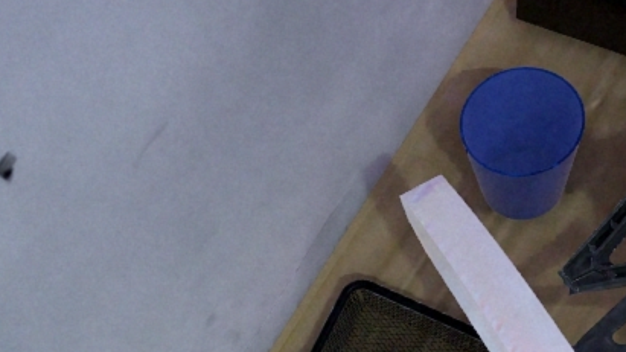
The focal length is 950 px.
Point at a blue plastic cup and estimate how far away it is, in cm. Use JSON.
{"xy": [512, 128], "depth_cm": 67.5}
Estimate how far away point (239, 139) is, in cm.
52.7
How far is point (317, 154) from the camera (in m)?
0.62
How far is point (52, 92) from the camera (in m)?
0.38
